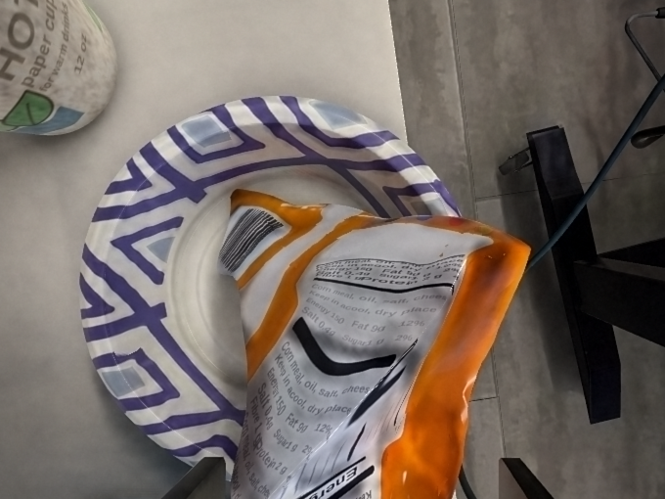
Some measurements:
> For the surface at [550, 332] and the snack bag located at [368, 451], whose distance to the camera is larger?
the surface at [550, 332]
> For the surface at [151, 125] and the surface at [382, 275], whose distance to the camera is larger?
the surface at [151, 125]
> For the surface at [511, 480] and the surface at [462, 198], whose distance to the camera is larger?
the surface at [462, 198]
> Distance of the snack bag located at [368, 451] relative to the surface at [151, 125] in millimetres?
166 mm
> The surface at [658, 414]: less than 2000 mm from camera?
yep
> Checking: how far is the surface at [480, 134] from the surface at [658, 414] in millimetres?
790 mm
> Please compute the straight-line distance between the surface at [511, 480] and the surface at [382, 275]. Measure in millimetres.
68 mm
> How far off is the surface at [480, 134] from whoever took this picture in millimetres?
1054 mm
